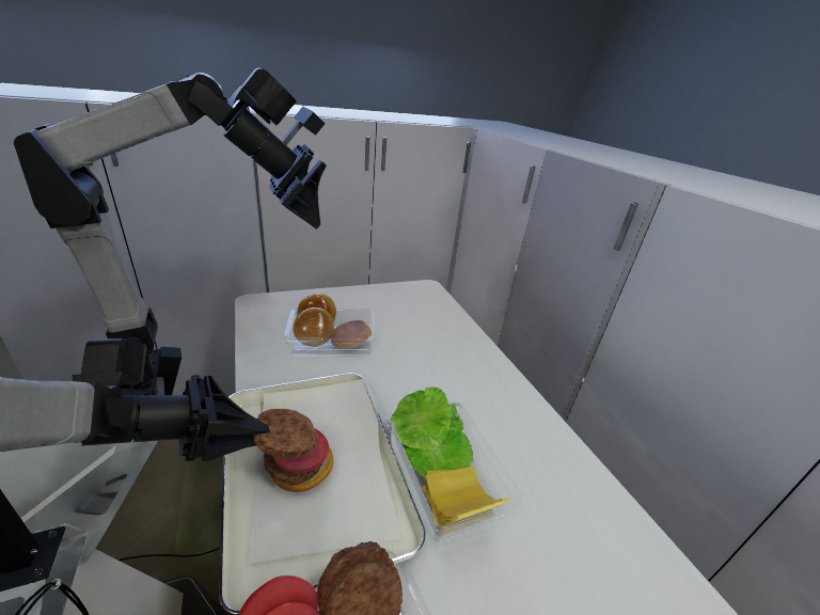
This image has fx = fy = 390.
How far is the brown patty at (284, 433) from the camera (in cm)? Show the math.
Physical size: about 7.8 cm
Edge pixels: (260, 433), (315, 433)
Size in the image = 315 - 260 = 55 px
Depth = focal length * physical size / size in the image = 390 * 7.8 / 55 = 55.3 cm
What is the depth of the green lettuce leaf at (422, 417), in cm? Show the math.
Physical size: about 10.0 cm
Edge pixels: (412, 392), (434, 447)
Size in the image = sqrt((434 - 412)^2 + (447 - 392)^2) = 59 px
Depth = focal length * physical size / size in the image = 390 * 10.0 / 59 = 66.1 cm
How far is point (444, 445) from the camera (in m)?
0.642
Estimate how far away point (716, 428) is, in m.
0.741
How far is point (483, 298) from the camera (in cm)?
148.2
